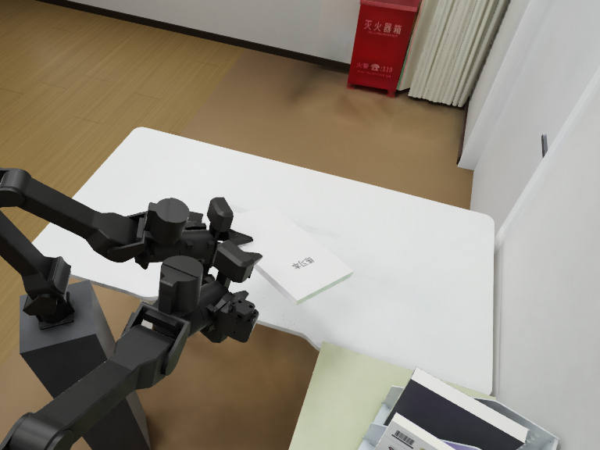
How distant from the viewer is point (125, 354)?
592mm

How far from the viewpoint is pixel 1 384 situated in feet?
5.440

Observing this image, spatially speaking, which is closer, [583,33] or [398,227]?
[398,227]

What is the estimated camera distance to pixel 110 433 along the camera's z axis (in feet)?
4.385

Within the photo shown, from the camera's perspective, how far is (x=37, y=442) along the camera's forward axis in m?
0.449

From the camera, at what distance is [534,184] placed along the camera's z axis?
1213 millimetres

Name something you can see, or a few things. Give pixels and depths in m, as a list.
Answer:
- book [301,255]: 0.971 m

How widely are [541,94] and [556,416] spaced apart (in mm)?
1338

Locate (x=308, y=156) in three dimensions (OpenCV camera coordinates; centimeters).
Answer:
(5.0, -37.8, 262.6)

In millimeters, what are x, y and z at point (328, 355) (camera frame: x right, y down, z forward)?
(63, 289, 1056)

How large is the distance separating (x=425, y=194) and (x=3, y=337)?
78.58 inches

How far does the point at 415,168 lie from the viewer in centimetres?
263.8

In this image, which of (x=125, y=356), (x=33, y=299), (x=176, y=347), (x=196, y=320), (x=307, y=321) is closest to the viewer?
(x=125, y=356)

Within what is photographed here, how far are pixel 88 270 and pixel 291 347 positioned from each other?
0.912 m

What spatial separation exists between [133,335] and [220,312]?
0.140 metres

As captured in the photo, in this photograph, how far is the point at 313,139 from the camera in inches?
107.55

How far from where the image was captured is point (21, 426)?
45.6 cm

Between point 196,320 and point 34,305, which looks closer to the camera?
point 196,320
